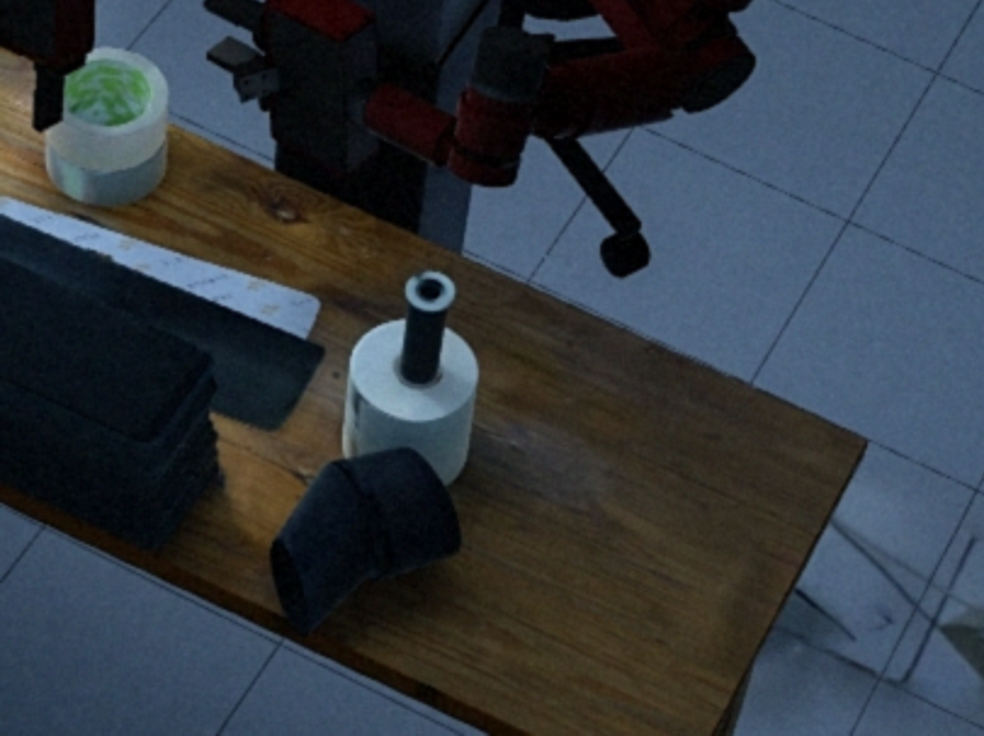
How far is the white printed sheet at (215, 285) from where the picture was taken in feet? Roughly is fine. Number only.
=> 9
The black bent cylinder at (336, 518) less wide than 0.4 ft? True or false?
=> True
how far the black bent cylinder at (336, 518) from the white printed sheet at (215, 285)
Give it in feet. Roughly is fine. Number only.
=> 1
